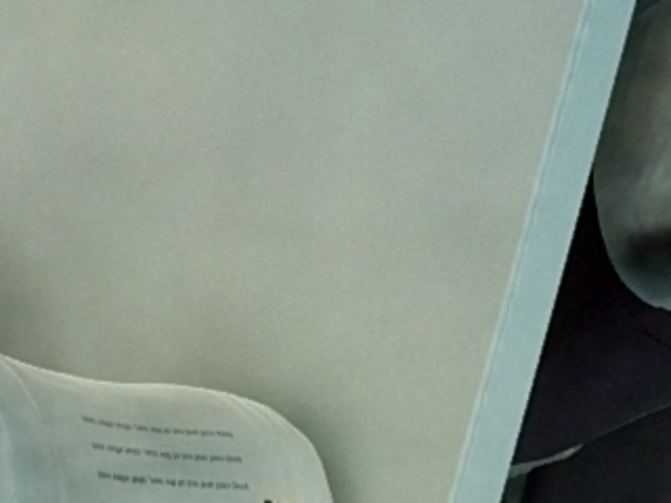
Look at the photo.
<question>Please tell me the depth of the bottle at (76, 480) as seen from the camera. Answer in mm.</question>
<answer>Around 245 mm</answer>
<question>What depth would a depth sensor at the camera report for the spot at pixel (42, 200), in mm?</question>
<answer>Around 401 mm</answer>
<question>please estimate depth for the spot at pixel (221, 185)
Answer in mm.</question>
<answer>Around 363 mm</answer>
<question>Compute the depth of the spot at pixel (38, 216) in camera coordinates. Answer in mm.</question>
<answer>Around 400 mm</answer>
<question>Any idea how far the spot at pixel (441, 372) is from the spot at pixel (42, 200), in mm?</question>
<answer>Around 149 mm</answer>
